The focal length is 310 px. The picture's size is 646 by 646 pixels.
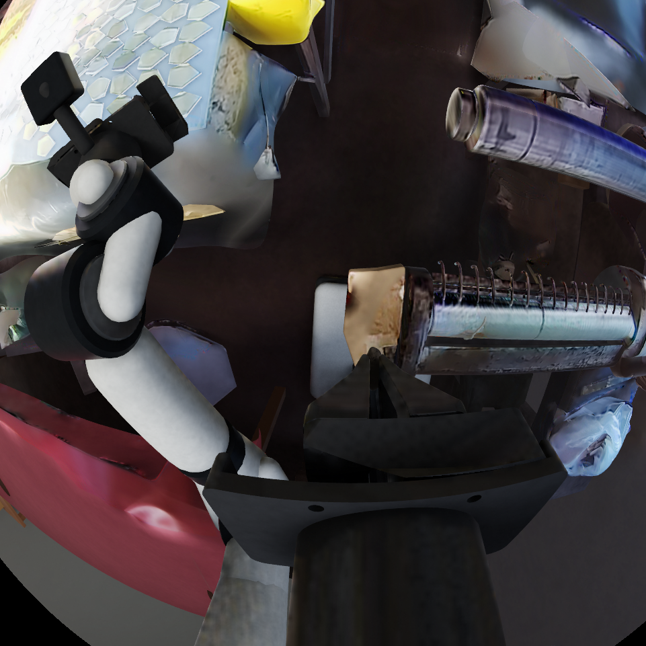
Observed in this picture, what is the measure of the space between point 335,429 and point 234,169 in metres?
0.48

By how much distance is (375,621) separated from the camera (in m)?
0.04

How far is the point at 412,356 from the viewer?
228 mm

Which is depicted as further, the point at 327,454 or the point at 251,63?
the point at 251,63

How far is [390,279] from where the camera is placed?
0.21 meters

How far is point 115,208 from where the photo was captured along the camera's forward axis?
12.5 cm

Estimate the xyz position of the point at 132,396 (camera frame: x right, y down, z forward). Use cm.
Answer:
(-11.5, 4.7, 15.9)

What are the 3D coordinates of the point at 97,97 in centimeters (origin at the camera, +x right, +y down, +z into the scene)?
(-39.6, -35.2, 31.7)

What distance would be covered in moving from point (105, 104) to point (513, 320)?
638 mm

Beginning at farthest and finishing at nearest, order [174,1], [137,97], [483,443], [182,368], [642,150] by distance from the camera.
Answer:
[182,368], [174,1], [137,97], [642,150], [483,443]

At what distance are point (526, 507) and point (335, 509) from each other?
0.196ft

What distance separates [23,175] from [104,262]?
60.4 centimetres

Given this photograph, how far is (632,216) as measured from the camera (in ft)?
0.75

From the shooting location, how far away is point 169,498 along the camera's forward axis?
0.50 metres

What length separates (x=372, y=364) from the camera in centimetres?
15.9

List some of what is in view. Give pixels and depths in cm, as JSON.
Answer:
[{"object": "crumpled plastic bag", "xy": [572, 439], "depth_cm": 43.5}, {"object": "long cylinder", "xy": [517, 116], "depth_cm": 10.7}, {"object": "light blue tiled board", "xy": [201, 64], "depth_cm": 31.2}]

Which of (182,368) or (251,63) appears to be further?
(182,368)

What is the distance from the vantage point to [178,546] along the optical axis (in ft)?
1.88
